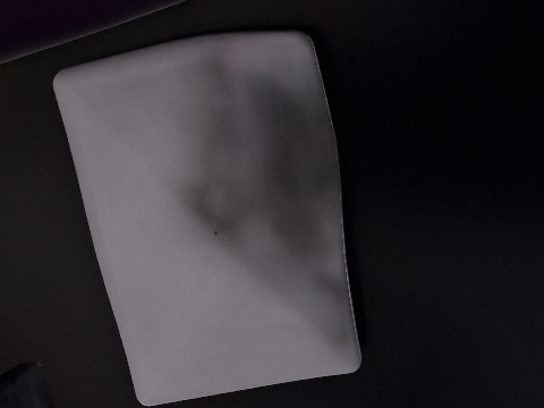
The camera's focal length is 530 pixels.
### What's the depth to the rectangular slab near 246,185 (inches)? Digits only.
7.7

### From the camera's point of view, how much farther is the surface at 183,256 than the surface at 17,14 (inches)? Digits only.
1.4

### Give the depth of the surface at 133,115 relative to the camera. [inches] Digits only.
7.5

